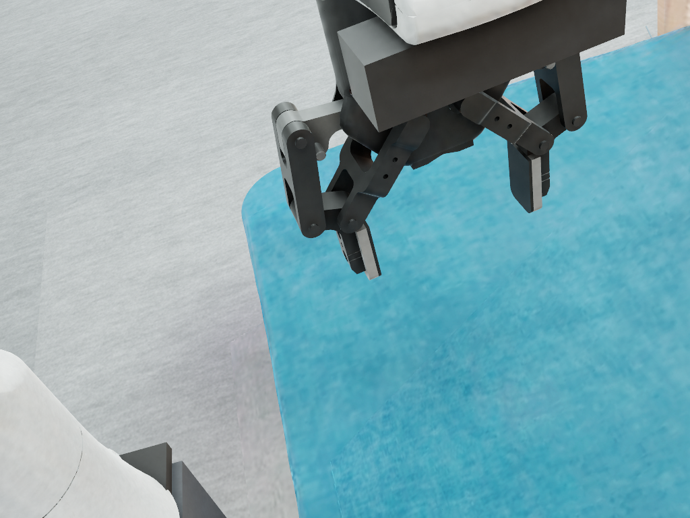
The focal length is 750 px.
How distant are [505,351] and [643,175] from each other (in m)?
0.264

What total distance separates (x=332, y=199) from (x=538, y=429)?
0.352 m

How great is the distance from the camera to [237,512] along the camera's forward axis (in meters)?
1.413

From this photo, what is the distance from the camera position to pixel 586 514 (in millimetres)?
561

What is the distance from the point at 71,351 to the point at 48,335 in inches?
4.04

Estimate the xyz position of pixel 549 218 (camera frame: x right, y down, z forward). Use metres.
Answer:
(0.212, -0.041, 0.777)

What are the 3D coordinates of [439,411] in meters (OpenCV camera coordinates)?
(0.082, 0.132, 0.651)

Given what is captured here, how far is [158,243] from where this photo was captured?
201.1 centimetres

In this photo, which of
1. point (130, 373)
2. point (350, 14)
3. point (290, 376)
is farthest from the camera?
point (130, 373)

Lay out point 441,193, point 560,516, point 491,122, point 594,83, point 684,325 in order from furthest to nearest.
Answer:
1. point 594,83
2. point 441,193
3. point 684,325
4. point 560,516
5. point 491,122

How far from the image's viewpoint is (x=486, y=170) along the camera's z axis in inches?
33.48

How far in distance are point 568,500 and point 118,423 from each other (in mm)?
1253

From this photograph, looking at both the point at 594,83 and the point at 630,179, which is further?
the point at 594,83

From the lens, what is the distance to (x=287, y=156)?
1.049 feet

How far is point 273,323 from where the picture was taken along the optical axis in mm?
767

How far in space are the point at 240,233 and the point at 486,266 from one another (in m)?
1.279

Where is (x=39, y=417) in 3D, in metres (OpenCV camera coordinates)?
(-0.197, 0.102, 0.485)

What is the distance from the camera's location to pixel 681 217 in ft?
2.417

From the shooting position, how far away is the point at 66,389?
1728 millimetres

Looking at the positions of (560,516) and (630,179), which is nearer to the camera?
(560,516)

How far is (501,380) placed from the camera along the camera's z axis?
0.658m

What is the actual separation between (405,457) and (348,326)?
0.158 m

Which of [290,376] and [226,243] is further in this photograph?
[226,243]
